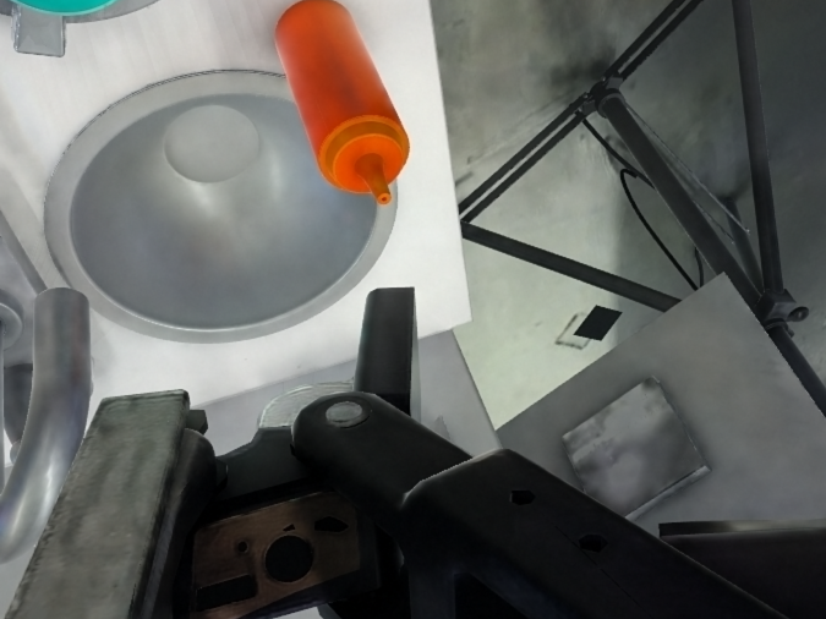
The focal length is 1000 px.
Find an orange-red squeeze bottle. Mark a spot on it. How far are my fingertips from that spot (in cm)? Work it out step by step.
Where the fingertips would meet: pixel (649, 307), depth ≈ 16.9 cm
Orange-red squeeze bottle: pixel (339, 67), depth ≈ 37.7 cm
Ahead = object depth − fingertip depth = 37.7 − 16.9 = 20.8 cm
Right of the fingertips ≈ -7.9 cm
Down from the fingertips ≈ -9.6 cm
Total distance = √(ahead² + right² + down²) = √(20.8² + (-7.9)² + (-9.6)²) = 24.2 cm
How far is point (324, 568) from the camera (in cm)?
11.3
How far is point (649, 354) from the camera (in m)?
0.773
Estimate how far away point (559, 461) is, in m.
0.776
